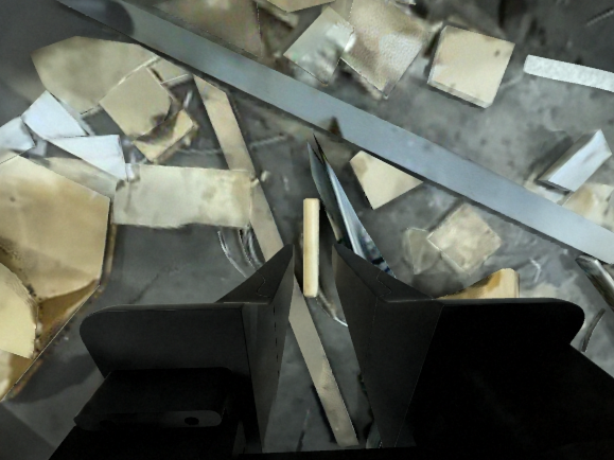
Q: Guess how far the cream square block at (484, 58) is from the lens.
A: Around 0.129 m.
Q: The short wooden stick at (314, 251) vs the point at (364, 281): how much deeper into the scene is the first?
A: Around 0.074 m.
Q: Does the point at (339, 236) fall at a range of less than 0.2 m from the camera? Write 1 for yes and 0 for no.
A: 1
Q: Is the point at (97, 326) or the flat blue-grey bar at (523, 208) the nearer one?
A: The point at (97, 326).
